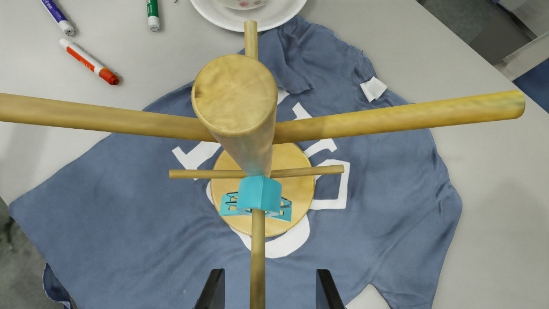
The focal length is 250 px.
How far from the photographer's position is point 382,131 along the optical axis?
0.09 m

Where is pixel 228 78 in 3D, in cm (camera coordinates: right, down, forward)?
(-1.2, -2.0, 6.7)

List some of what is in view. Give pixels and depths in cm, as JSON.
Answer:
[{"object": "red marker", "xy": [86, 58], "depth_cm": 42.5}, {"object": "wooden mug tree", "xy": [251, 98], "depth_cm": 6.6}, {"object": "green marker", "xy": [154, 10], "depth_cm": 44.7}, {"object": "blue marker", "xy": [60, 21], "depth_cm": 43.8}, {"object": "turquoise clip", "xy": [253, 192], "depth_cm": 17.1}]

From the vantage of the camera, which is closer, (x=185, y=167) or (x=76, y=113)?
(x=76, y=113)

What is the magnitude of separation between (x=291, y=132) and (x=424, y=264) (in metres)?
0.40

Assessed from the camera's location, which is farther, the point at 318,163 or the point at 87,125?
the point at 318,163

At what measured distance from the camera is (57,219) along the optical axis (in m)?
0.39

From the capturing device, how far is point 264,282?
0.487ft

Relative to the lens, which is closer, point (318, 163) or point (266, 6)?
point (318, 163)

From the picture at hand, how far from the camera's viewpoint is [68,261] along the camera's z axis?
380 millimetres

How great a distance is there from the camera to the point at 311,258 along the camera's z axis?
15.22 inches

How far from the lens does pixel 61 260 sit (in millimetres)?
380

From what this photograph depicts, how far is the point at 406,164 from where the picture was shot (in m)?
0.42

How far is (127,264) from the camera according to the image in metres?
0.38

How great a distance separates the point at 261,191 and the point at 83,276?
0.38 meters

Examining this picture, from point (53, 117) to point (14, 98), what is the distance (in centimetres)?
1.1

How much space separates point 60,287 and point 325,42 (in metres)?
0.59

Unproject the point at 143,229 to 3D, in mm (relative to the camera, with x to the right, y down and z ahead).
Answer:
(-201, 115, 390)
